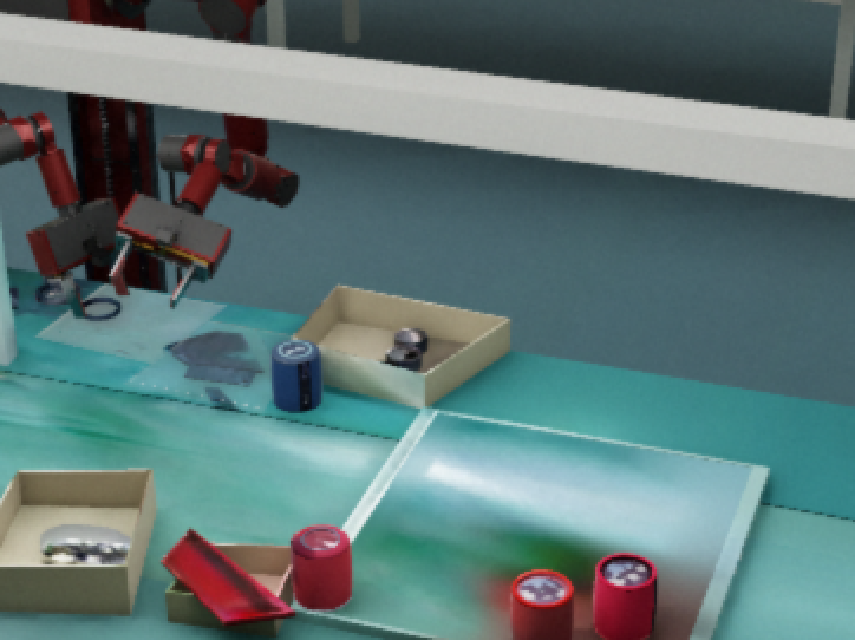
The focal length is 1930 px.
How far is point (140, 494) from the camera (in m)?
2.645
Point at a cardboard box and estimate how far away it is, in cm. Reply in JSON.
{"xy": [355, 327], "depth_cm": 311.1}
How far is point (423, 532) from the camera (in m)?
2.591
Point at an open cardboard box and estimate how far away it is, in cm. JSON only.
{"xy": [95, 567], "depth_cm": 241.7}
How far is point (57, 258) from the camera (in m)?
3.051
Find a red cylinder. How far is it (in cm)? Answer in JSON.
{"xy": [622, 624], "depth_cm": 236.2}
